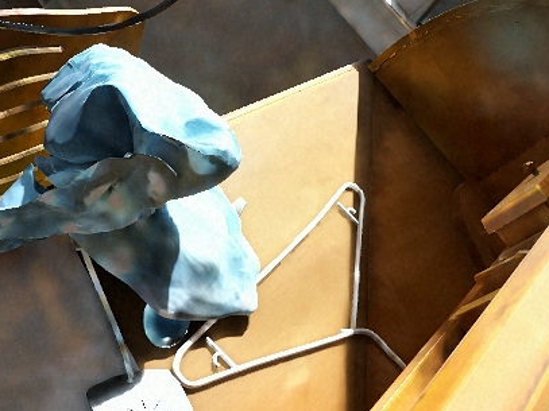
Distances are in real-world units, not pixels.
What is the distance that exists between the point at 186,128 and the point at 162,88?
0.181 ft

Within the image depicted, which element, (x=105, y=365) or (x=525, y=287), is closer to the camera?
(x=525, y=287)

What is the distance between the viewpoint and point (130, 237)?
545 millimetres

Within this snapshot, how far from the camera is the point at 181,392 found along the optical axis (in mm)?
534

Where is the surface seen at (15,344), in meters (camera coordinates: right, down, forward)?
(-0.238, 0.127, 0.489)

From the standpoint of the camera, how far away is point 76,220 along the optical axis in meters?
0.470

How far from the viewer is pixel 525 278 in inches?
11.86

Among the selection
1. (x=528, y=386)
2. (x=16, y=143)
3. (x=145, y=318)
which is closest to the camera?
(x=528, y=386)

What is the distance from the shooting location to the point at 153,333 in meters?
0.560

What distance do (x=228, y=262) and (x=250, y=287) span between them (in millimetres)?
42

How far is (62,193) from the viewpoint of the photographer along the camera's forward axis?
1.452ft

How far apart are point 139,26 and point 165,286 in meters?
0.393

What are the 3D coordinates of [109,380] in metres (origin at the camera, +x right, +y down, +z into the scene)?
(-0.157, 0.167, 0.509)

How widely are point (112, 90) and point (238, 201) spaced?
0.253 metres

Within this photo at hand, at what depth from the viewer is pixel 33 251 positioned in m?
0.542

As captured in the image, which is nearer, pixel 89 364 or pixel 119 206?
pixel 119 206

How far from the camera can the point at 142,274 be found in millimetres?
537
